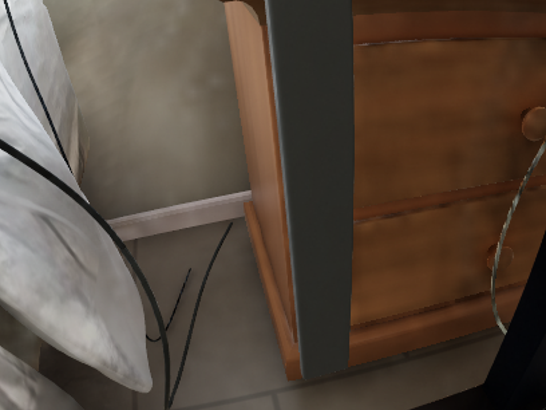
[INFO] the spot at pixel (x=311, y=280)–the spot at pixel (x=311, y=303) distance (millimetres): 10
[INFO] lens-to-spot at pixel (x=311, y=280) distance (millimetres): 138
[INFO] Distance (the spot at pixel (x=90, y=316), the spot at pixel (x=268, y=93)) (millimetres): 251
